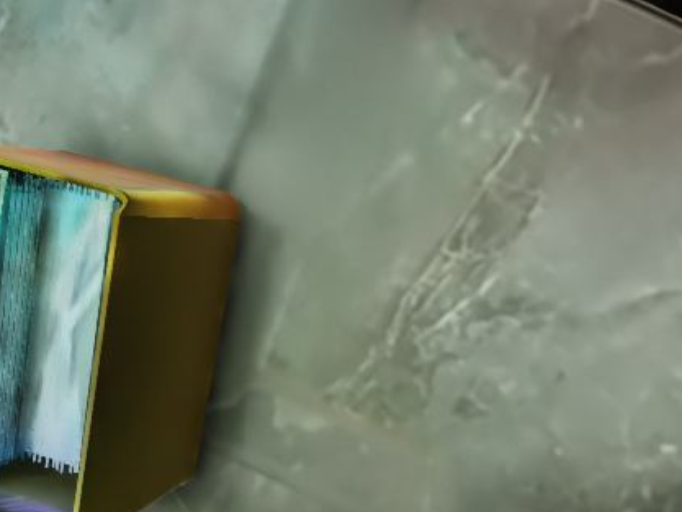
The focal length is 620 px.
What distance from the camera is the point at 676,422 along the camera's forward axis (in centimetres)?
18.2

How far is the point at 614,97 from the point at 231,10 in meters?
0.127

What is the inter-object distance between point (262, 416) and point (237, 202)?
7.7cm

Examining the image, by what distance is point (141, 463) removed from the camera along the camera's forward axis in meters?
0.202

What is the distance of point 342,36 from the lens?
20.8 centimetres

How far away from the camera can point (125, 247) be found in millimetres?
172

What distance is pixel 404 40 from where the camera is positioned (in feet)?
0.662

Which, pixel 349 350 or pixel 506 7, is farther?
pixel 349 350

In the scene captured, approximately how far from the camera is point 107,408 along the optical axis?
0.180m

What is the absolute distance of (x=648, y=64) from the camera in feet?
0.590

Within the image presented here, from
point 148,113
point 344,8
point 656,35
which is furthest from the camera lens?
point 148,113

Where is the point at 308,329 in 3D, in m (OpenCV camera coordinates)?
(-0.011, 0.026, 0.219)

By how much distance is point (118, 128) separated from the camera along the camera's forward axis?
0.235m

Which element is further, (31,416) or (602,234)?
(31,416)

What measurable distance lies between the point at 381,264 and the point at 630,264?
80mm

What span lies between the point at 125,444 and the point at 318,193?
0.325ft

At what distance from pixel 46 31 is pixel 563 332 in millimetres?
208

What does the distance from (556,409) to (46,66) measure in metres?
0.215

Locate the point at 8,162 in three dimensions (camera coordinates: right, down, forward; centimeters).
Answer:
(-8.5, -2.3, 17.5)

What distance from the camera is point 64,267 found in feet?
0.689

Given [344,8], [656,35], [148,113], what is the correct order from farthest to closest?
[148,113]
[344,8]
[656,35]

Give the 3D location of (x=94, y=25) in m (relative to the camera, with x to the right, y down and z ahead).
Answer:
(-0.084, -0.079, 0.235)

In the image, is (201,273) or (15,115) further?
(15,115)
